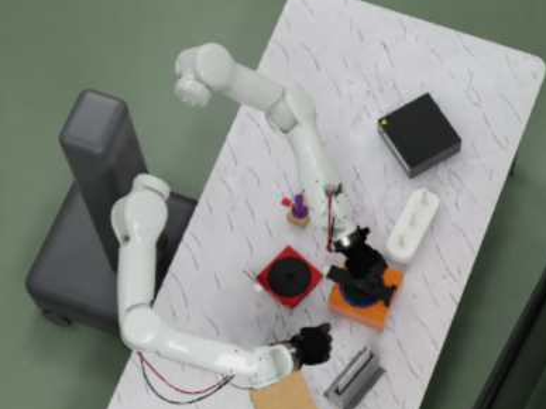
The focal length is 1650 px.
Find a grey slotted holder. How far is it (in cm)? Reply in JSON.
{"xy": [357, 391], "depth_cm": 444.7}
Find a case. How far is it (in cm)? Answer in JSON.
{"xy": [282, 277], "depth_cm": 458.6}
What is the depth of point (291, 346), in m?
4.134
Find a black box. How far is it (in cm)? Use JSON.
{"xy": [428, 129], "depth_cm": 469.0}
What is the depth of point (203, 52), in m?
4.222
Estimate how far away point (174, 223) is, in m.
5.186
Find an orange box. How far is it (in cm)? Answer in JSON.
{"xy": [340, 277], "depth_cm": 449.4}
